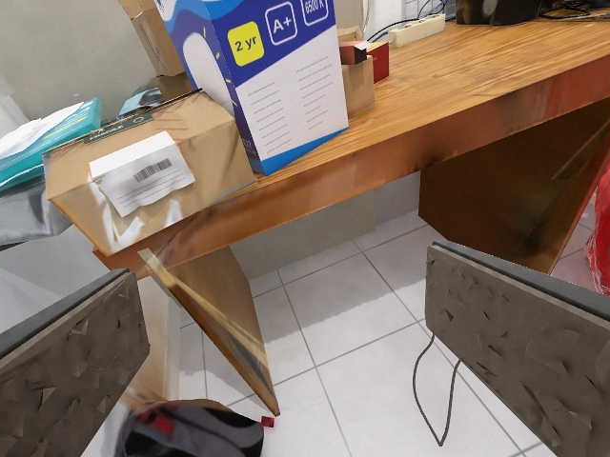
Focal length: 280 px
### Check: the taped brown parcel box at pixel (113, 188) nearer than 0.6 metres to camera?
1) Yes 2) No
1) Yes

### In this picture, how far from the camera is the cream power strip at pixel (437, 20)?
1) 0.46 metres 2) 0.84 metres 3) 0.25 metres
2) 0.84 metres

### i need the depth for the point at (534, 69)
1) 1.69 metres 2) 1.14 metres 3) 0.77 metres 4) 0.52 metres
4) 0.52 metres

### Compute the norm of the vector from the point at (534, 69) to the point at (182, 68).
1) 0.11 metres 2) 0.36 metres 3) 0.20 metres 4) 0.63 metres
4) 0.63 metres

